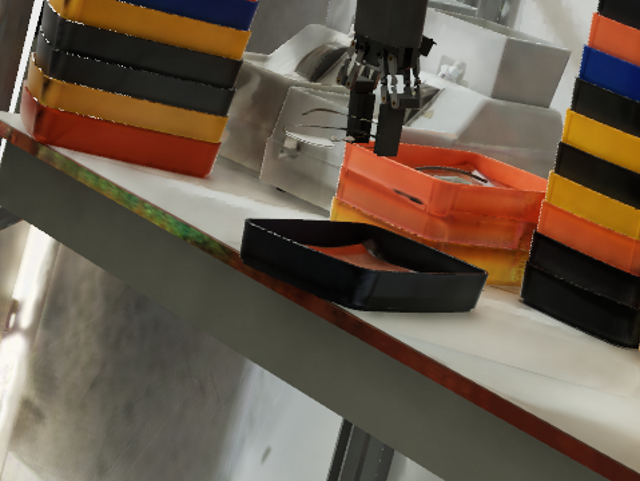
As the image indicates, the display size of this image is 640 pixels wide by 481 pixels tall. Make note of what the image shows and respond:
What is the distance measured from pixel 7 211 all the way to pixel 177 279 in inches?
18.96

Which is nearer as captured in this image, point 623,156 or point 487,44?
point 623,156

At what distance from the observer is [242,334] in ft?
10.456

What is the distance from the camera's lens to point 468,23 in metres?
3.581

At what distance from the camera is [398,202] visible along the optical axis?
3281 millimetres

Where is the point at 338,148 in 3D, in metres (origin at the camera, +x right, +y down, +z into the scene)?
(0.022, -0.106, 3.482)

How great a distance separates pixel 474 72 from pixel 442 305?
54.8 centimetres

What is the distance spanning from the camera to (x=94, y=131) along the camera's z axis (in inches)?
137.23

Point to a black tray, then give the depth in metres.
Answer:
(386, 290), 3.013 metres

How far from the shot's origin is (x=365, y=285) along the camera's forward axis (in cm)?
299.0

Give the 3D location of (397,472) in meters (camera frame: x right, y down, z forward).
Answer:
(0.106, 0.318, 4.124)

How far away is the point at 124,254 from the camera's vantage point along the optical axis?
339.7 centimetres

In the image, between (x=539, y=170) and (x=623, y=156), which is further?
(x=539, y=170)

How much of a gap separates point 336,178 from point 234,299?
32.2 centimetres

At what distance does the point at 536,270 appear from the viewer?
3.255 meters

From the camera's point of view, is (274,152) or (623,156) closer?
(623,156)

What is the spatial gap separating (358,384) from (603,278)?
0.332 m

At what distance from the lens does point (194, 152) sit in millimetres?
3518
